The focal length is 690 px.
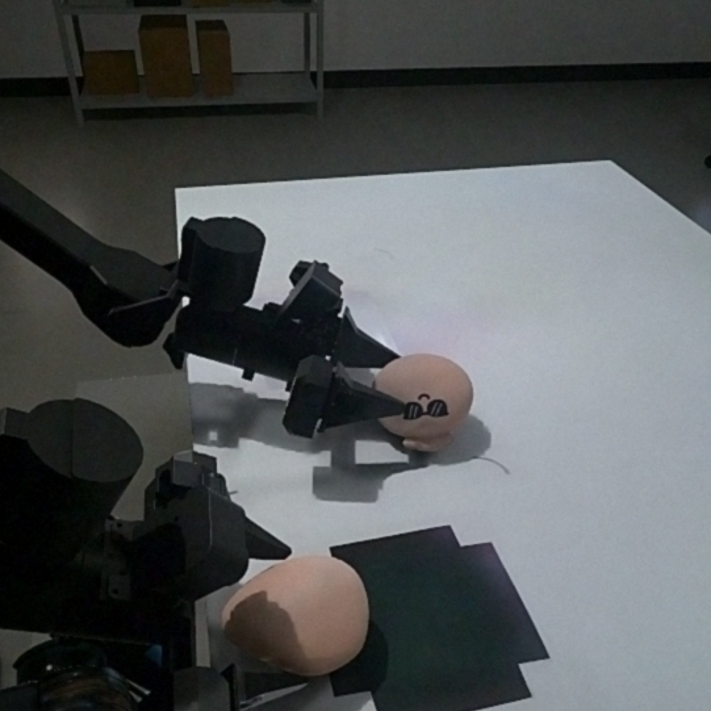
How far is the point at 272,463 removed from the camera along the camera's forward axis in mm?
634

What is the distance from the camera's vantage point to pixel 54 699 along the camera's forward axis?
65.3 centimetres

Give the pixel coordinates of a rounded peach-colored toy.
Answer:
[435, 380]

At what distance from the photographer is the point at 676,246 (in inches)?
39.71

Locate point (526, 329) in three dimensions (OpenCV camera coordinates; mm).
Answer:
(202, -31, 824)

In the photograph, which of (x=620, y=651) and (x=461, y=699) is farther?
(x=620, y=651)

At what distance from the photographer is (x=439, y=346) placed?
2.592 ft

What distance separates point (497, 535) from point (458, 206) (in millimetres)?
641

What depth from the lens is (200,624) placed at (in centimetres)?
130.8

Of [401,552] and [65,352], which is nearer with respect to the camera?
[401,552]

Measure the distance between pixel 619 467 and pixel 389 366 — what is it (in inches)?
9.17

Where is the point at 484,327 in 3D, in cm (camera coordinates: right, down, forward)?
(15.2, -3.3, 82.3)

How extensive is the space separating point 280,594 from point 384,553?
0.143 metres

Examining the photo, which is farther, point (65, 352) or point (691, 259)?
point (65, 352)

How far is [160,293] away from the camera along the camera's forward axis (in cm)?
58.7

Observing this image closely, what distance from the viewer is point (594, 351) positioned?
0.793 meters

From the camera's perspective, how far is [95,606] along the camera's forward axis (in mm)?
361

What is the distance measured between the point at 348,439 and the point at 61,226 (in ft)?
1.048
